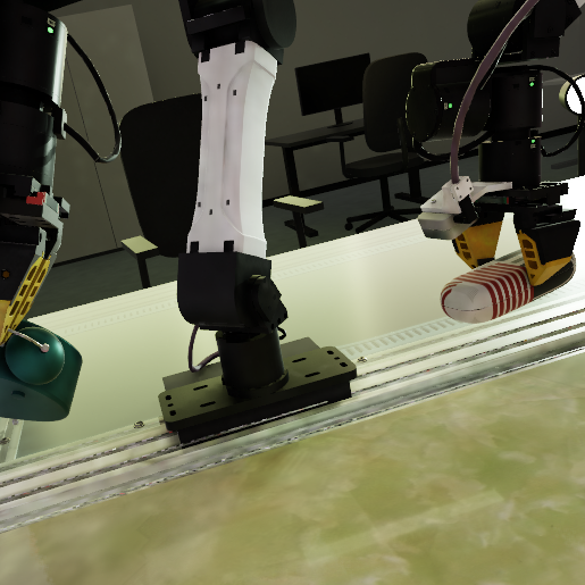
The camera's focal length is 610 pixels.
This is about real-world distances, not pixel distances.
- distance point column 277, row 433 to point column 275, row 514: 0.131 m.
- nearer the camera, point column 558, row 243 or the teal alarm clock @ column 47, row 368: The teal alarm clock @ column 47, row 368.
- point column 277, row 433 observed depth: 0.591 m.
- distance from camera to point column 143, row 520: 0.477 m.
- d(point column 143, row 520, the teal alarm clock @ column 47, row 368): 0.171 m.
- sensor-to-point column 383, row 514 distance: 0.448 m.
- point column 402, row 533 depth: 0.427 m.
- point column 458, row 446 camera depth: 0.513 m.
